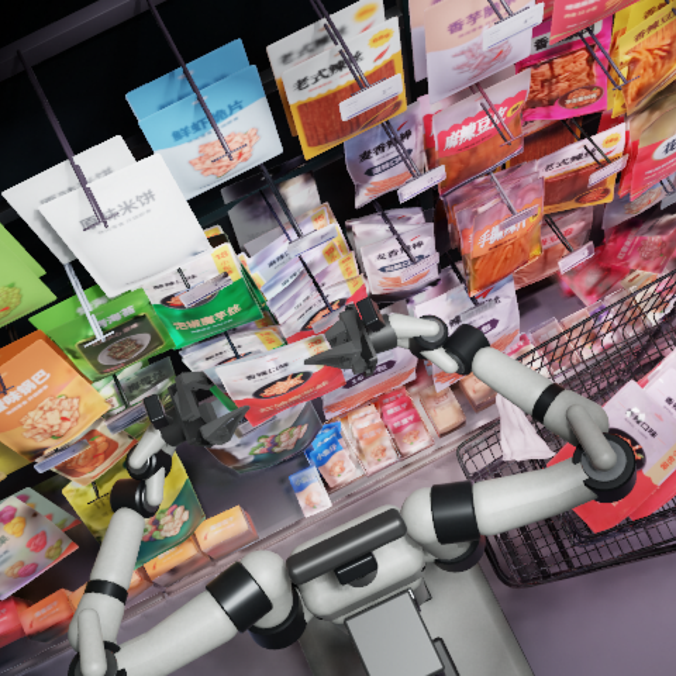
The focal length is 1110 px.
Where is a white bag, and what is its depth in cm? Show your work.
Pixel: (164, 235)
Opposite edges: (73, 253), (187, 201)
Size in pixels = √((187 - 73)² + (253 - 201)²) = 125 px
Actual size ≈ 17.0 cm
Depth = focal length × actual size / size in pixels = 1110 × 17.0 / 125 = 151.0 cm
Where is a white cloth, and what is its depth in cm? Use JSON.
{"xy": [516, 448], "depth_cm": 202.9}
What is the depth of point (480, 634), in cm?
262.2
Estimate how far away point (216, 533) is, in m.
2.638
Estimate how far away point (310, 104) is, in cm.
150.2
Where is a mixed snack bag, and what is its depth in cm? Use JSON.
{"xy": [35, 544], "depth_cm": 238.3}
